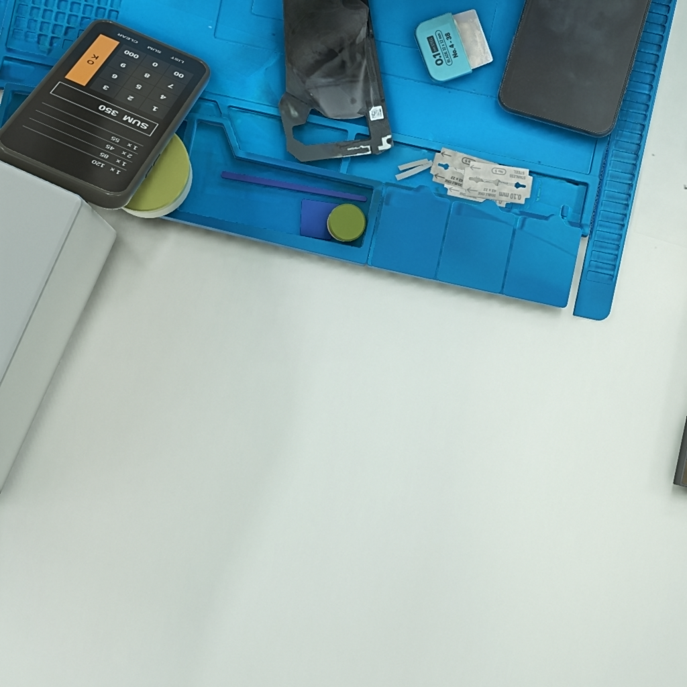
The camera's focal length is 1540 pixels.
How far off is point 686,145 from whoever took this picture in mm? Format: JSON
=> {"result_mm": 969}
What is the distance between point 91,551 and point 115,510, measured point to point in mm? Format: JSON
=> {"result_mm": 29}
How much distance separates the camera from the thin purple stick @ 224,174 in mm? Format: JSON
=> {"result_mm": 953}
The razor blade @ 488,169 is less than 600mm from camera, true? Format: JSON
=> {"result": false}
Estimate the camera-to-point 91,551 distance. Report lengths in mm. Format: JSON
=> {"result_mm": 946}
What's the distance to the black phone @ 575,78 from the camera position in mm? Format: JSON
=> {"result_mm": 952}
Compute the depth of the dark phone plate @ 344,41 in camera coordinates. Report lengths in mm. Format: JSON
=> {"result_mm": 952}
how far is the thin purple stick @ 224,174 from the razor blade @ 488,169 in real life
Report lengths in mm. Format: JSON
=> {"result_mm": 164}
